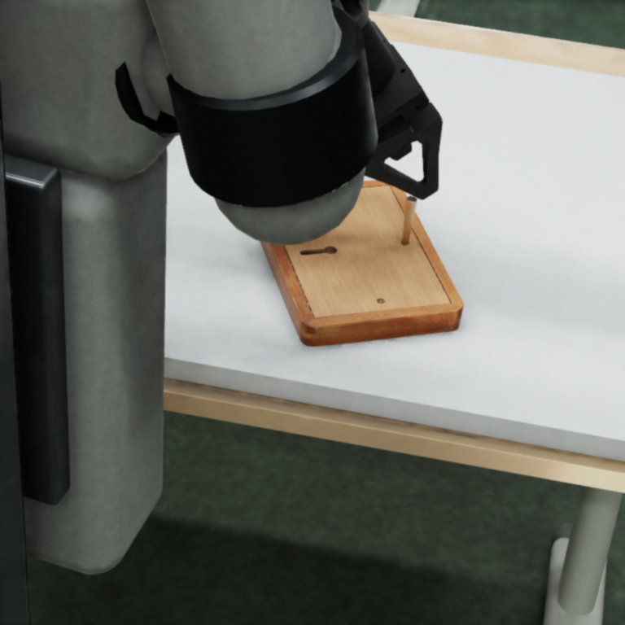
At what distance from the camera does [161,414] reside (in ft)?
3.297

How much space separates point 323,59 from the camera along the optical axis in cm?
76.8

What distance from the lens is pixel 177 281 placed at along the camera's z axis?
1227 millimetres

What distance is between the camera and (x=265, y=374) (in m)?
1.151

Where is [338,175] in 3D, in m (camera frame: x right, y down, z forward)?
(0.012, -0.065, 0.794)

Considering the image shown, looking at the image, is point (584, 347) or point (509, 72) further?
point (509, 72)

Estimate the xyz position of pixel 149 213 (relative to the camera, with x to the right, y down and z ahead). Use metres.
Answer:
(-0.087, -0.053, 0.891)

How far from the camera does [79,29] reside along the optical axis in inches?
30.75

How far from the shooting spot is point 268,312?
1206mm

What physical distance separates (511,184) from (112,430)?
53.5cm

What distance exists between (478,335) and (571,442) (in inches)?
4.49

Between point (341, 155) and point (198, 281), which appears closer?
point (341, 155)

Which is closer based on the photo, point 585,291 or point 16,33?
point 16,33

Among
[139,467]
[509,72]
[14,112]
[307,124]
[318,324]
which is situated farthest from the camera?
[509,72]

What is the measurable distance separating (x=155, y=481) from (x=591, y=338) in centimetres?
35.9

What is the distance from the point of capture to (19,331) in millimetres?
875

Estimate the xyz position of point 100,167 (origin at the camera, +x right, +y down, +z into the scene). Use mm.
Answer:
(-105, -72, 828)

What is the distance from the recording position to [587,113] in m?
1.459

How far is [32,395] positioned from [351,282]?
36.2 cm

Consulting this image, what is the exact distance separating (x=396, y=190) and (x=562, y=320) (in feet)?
0.576

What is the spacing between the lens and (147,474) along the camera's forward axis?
1.009 meters

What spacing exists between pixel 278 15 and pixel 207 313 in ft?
1.593

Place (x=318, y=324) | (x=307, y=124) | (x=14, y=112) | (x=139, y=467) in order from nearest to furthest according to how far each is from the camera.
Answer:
(x=307, y=124) → (x=14, y=112) → (x=139, y=467) → (x=318, y=324)
